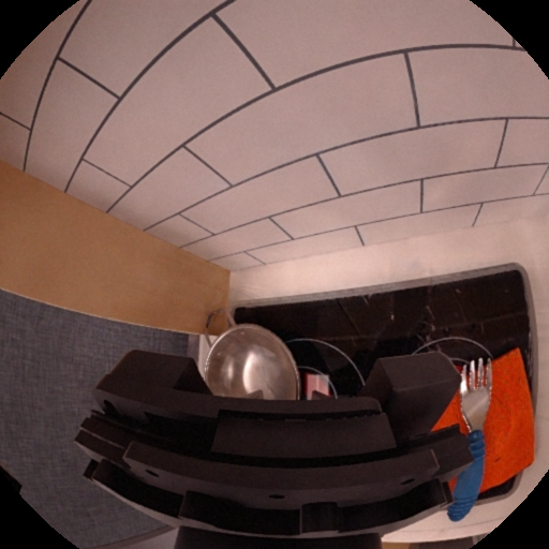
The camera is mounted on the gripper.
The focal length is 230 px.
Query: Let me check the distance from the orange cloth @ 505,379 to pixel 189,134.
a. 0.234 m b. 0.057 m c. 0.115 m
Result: a.
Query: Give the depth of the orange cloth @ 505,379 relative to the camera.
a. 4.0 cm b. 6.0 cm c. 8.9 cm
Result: c.
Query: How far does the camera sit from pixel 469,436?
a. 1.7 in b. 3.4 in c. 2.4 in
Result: b.
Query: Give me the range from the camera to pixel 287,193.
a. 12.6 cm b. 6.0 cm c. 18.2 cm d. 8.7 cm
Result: a.
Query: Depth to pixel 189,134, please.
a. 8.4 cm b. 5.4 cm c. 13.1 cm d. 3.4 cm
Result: a.
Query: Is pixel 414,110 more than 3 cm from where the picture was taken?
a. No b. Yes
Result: b.
